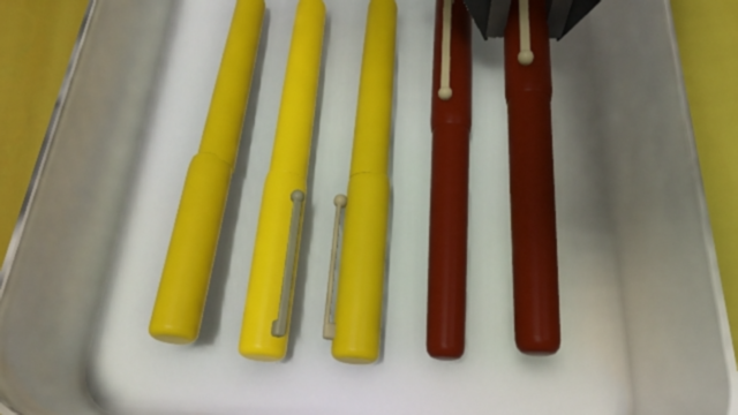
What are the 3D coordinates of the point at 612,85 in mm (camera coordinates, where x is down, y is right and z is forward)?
(-42, 84, 212)

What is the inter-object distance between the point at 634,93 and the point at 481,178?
0.056 metres

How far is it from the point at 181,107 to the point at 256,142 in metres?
0.035

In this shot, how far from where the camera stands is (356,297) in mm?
185

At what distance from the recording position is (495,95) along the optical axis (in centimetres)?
22.9

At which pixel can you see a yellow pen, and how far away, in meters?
[232,84], 0.220 meters

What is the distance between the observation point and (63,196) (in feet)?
0.605

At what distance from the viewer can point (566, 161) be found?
21.6cm

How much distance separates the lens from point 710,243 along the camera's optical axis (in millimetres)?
152

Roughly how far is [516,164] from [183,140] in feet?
0.406

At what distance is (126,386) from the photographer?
0.193m

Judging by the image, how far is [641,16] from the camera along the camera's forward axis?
19.6 cm

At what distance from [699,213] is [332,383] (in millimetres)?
113

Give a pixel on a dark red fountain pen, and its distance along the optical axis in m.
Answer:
[453,322], 0.182 m

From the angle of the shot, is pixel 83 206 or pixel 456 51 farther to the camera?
pixel 456 51

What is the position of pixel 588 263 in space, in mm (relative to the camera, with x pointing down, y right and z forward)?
(18, 71, 200)

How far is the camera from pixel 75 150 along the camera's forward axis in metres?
0.190

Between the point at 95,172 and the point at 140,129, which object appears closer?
the point at 95,172

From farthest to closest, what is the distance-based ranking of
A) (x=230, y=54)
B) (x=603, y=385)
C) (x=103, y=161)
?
(x=230, y=54), (x=103, y=161), (x=603, y=385)
